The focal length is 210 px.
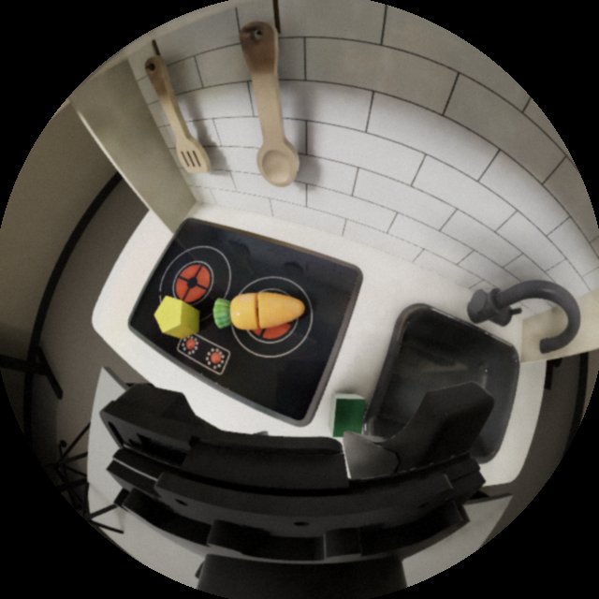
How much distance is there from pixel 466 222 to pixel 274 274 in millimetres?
215

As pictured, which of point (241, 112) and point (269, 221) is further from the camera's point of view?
point (269, 221)

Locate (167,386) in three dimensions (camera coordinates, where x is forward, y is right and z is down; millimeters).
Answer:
(207, -160, 105)

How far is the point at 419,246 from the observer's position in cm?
21.3

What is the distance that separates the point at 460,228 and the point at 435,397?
196 millimetres

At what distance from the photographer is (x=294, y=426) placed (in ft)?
0.63

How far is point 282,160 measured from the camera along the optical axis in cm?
15.1

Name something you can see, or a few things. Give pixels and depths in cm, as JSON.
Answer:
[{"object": "wooden slotted spatula", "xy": [197, 156], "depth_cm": 17.3}, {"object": "tap spout", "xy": [503, 299], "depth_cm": 16.1}, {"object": "yellow block", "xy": [168, 316], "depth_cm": 18.8}, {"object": "toy carrot", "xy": [282, 304], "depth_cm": 19.9}, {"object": "green block", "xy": [347, 414], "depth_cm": 16.1}, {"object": "wooden spoon", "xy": [282, 152], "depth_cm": 13.9}]

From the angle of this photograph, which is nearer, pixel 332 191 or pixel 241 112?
pixel 241 112

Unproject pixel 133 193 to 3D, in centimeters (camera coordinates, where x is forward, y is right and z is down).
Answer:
(114.4, -129.3, -82.7)

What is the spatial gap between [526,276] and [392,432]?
0.832ft

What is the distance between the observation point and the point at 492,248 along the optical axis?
6.01 inches

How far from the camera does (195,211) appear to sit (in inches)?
11.36

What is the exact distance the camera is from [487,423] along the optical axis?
0.632 feet

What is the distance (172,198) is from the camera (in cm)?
24.5

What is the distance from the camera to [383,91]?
8.4 centimetres

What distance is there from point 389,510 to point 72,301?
72.01 inches
